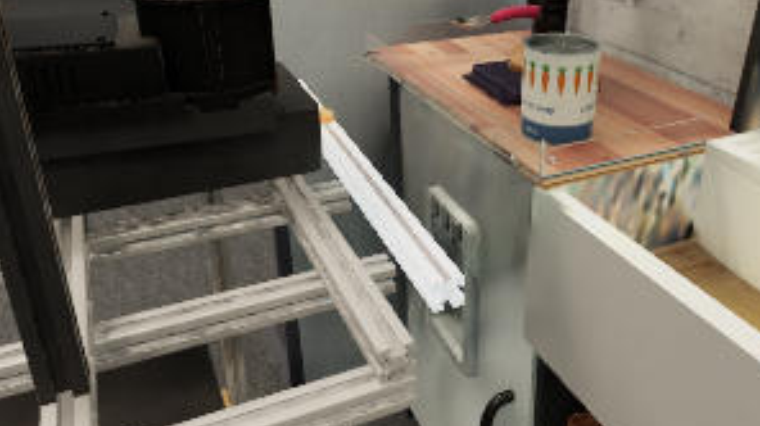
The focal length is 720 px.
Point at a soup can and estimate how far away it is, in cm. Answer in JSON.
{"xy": [553, 119], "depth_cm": 57.9}
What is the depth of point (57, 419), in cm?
30.5
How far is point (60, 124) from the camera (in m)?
0.429
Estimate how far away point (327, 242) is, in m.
0.452
